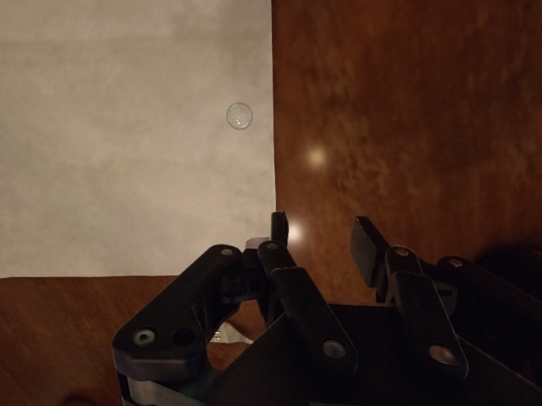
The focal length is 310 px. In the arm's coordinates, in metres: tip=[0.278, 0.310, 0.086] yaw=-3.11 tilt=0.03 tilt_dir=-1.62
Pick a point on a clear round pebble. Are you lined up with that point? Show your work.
Clear round pebble: at (234, 115)
Going straight down, the gripper lands at: (304, 194)
Error right in the image ≈ -0.052 m
Error up in the image ≈ 0.055 m
Image right, in the arm's axes = (cos(yaw), sin(yaw)) = (cos(-3.11), sin(-3.11)) = (-1.000, -0.032)
Image up, in the arm's axes = (-sin(yaw), cos(yaw)) = (0.032, -1.000)
Move = error right × image right + error up × image up = -0.052 × (-1.000, -0.032) + 0.055 × (0.032, -1.000) = (0.054, -0.053) m
Goal = tip + move = (0.278, 0.310) + (0.054, -0.053) = (0.332, 0.257) m
Distance to move = √(0.054² + (-0.053)²) = 0.076 m
Lined up (within 0.02 m)? 0.076 ≥ 0.02, so no
